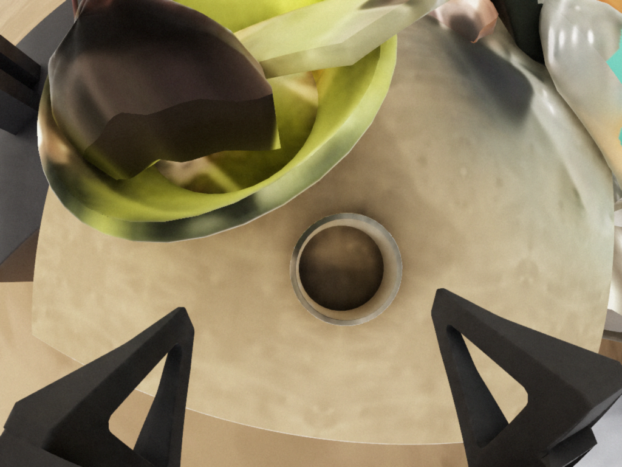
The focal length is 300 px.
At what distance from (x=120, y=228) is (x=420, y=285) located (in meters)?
0.159

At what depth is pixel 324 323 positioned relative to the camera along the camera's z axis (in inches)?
6.60

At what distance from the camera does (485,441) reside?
70 mm

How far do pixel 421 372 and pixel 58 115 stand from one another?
0.257m

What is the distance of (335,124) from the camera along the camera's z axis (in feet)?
0.404

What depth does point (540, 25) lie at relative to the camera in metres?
0.145

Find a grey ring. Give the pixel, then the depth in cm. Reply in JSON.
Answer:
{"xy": [345, 317], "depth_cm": 14.8}

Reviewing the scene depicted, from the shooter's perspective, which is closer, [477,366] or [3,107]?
[477,366]

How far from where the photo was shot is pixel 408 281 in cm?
16.9

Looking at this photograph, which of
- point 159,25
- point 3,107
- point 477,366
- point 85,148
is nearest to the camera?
point 159,25

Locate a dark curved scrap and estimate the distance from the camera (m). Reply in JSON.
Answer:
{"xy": [118, 97], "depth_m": 0.088}

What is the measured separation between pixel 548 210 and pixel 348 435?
21.4 cm

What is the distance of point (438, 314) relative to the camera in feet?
0.347

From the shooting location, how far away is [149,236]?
0.096 meters

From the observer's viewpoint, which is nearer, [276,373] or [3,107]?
[276,373]

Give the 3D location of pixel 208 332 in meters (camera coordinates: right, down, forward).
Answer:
(-0.063, 0.061, 0.167)

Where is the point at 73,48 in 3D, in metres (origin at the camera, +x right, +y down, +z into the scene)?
(-0.105, -0.082, 0.083)

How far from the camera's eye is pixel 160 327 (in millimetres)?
86

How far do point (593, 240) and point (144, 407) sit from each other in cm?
85.0
